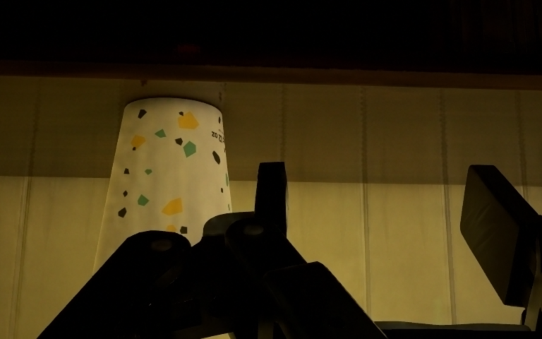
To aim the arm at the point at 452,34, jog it 7.1 cm right and 1.4 cm up.
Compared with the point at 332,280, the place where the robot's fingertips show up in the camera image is higher.
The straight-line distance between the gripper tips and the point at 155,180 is 17.2 cm.
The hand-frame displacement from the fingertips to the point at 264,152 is 3.6 cm left, 9.4 cm down and 27.3 cm forward.
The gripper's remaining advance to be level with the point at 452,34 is 17.8 cm.
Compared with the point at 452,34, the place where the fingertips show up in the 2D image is lower.
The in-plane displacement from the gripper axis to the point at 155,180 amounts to 9.2 cm left and 5.6 cm down.
